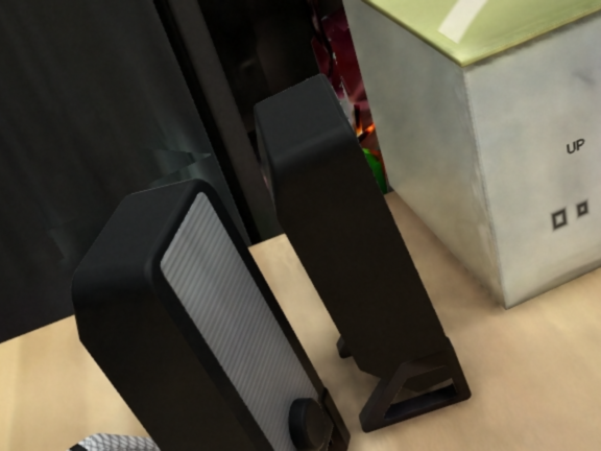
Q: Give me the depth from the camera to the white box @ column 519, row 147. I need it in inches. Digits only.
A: 16.7
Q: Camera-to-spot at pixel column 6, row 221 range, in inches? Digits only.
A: 31.6
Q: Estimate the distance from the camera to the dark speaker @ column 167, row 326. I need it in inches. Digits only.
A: 12.2
